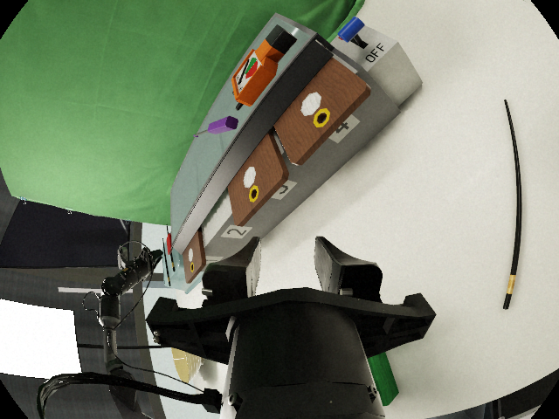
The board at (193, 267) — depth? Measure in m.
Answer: 0.446
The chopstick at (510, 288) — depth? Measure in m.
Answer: 0.131
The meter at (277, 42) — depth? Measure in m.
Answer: 0.233
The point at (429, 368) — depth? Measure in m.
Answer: 0.182
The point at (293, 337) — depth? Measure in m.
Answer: 0.064
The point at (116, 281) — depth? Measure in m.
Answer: 0.469
